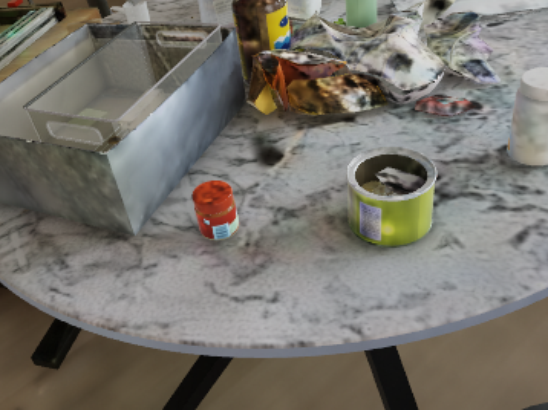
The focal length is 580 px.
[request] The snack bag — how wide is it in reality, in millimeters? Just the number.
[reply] 82
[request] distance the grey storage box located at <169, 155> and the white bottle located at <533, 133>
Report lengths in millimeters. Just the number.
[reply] 396
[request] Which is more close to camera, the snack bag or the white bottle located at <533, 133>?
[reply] white bottle
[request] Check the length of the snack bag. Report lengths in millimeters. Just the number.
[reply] 167
